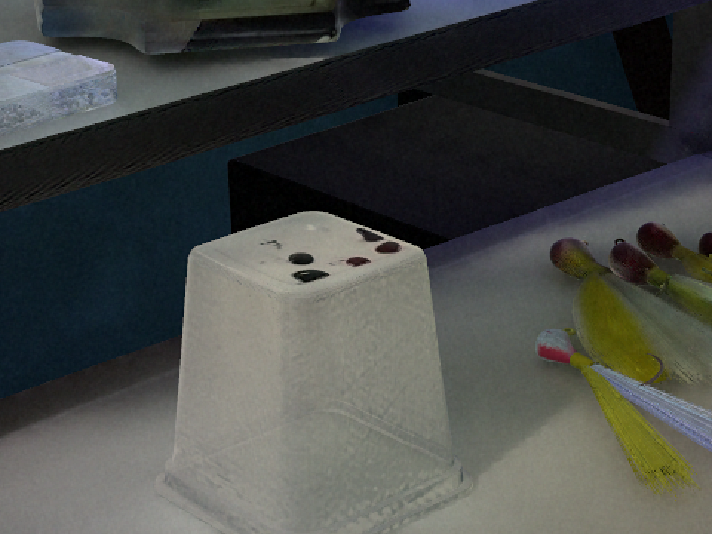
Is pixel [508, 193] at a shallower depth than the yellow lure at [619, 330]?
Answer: Nope.
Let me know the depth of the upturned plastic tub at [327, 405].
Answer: 52.8 centimeters.
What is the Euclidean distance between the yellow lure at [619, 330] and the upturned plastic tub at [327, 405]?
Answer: 16.2 centimeters.
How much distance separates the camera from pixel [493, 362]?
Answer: 65.4 centimeters.
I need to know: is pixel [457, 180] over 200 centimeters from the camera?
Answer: Nope.
